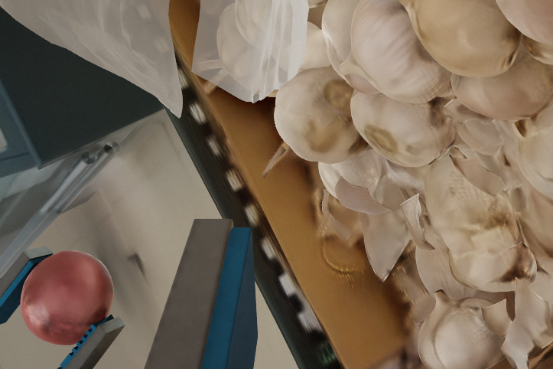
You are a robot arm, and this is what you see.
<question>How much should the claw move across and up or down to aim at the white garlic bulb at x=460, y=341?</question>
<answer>right by 4.7 centimetres and down by 23.2 centimetres</answer>
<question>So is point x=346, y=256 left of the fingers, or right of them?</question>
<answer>left</answer>
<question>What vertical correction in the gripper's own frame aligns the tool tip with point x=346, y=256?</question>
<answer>down by 23.6 centimetres</answer>
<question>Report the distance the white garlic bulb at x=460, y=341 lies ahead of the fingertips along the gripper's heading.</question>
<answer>25.0 centimetres</answer>
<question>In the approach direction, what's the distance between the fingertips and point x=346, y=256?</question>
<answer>33.1 centimetres</answer>
